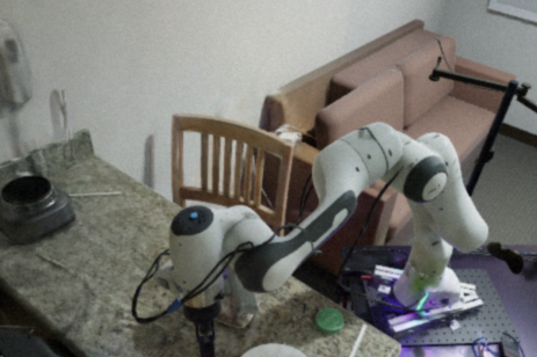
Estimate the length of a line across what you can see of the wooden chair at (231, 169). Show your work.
True size ≈ 47.3 cm
Endpoints: (171, 154), (288, 185)
Size in pixels = √((288 - 171)² + (185 - 154)²) = 121 px
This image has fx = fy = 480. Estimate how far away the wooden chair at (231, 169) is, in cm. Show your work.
Distance = focal length · true size / size in pixels = 480 · 47.3 / 121 = 187.6 cm
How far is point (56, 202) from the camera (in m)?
1.328
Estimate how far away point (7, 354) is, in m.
0.962
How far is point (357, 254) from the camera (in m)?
1.719
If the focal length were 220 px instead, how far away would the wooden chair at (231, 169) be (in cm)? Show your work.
Distance = focal length · true size / size in pixels = 220 · 47.3 / 121 = 86.0 cm
